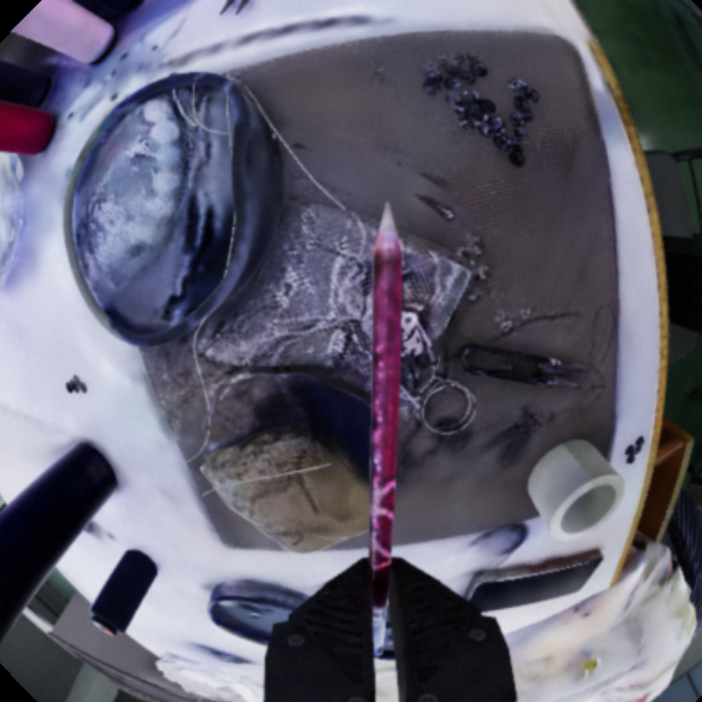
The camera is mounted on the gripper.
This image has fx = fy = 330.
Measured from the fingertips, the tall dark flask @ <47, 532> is 25 cm away.
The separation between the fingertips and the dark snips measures 14 cm.
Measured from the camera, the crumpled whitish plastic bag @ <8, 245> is 14 cm away.
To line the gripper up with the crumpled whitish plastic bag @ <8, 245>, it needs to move 30 cm left.
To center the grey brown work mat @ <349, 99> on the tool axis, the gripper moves 2 cm left and 23 cm up.
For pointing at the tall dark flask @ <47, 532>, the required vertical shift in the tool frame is down.
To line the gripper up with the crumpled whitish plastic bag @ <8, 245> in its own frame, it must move 18 cm up.
